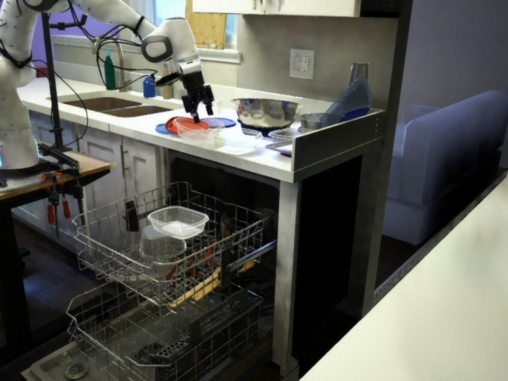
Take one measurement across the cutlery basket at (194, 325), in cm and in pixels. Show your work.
Physical span ≈ 40.1 cm
Opposite edges: (156, 376), (247, 293)
Span in pixels = sqrt((247 - 156)^2 + (376 - 293)^2) = 123 px
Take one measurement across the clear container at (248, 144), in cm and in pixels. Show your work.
Physical span ≈ 15.7 cm
Opposite edges: (213, 141), (257, 141)
Span in pixels = 257 - 213 = 44 px
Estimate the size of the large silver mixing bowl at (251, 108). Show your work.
Physical span ≈ 22.9 cm
Opposite edges: (236, 111), (295, 114)
Span in pixels = sqrt((295 - 236)^2 + (114 - 111)^2) = 59 px
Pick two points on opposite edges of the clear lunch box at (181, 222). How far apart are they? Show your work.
Physical span ≈ 21.5 cm
Opposite edges: (149, 213), (203, 229)
Span in pixels = sqrt((203 - 149)^2 + (229 - 213)^2) = 56 px
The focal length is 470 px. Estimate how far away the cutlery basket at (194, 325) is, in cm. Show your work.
Depth = focal length * physical span / span in pixels = 470 * 40.1 / 123 = 153.2 cm
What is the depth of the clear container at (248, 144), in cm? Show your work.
Depth = focal length * physical span / span in pixels = 470 * 15.7 / 44 = 167.7 cm
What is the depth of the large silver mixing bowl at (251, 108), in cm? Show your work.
Depth = focal length * physical span / span in pixels = 470 * 22.9 / 59 = 182.4 cm
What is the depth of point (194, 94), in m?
1.592
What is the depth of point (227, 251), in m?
1.520
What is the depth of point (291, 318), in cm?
169.8
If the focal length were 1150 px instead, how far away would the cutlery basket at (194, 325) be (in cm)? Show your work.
Depth = focal length * physical span / span in pixels = 1150 * 40.1 / 123 = 374.9 cm
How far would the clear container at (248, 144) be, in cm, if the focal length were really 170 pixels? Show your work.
Depth = focal length * physical span / span in pixels = 170 * 15.7 / 44 = 60.7 cm
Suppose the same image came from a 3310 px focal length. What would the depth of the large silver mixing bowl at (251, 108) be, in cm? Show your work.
Depth = focal length * physical span / span in pixels = 3310 * 22.9 / 59 = 1284.7 cm
